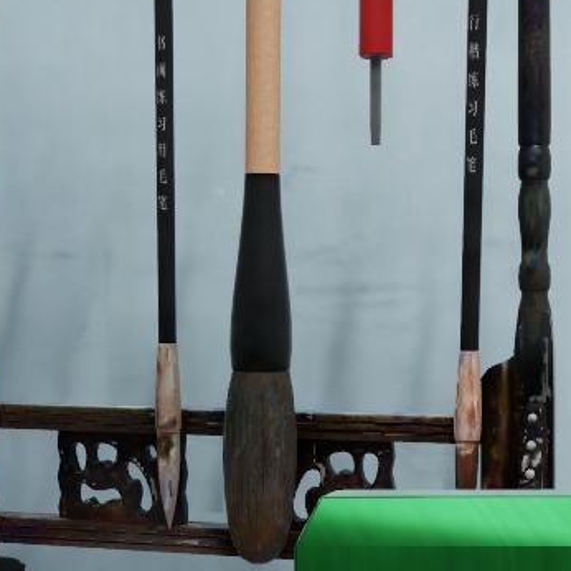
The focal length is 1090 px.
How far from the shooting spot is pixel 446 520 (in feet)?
0.348

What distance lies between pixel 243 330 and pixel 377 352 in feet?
0.545

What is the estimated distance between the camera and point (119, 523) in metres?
0.447

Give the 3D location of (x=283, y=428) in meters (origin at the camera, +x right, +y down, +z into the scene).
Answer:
(-0.001, 0.053, 0.403)

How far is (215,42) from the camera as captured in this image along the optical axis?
1.896 ft

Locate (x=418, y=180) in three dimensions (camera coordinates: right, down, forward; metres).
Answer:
(0.067, -0.053, 0.554)

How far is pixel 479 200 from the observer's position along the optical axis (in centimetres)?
39.7

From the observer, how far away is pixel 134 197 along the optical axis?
58.8cm

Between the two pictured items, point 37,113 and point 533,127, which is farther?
point 37,113

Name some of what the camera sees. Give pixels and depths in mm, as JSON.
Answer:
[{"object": "large thick brush", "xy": [268, 419], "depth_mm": 402}]

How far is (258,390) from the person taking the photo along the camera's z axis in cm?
40.3

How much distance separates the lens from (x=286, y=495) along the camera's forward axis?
15.94 inches

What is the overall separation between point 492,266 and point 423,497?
1.469 ft

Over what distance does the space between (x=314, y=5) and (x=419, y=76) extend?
6.5cm

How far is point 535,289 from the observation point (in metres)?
0.397
